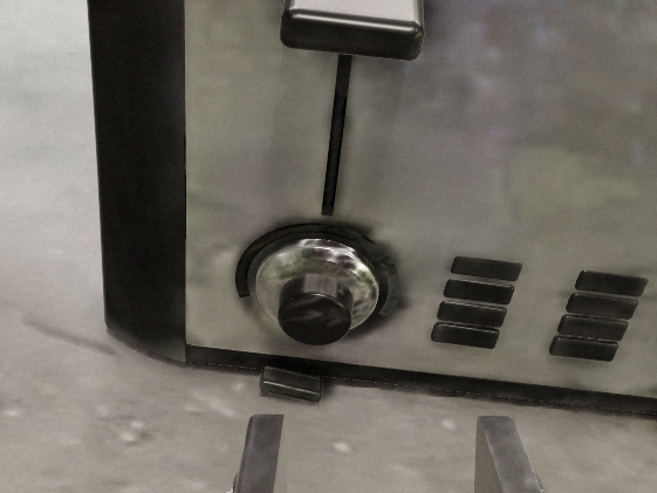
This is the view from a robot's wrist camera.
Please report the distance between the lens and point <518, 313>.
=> 0.278 meters
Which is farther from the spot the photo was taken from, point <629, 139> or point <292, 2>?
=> point <629, 139>
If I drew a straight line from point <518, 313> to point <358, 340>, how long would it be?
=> 0.053 meters
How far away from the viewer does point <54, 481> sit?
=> 0.266 meters
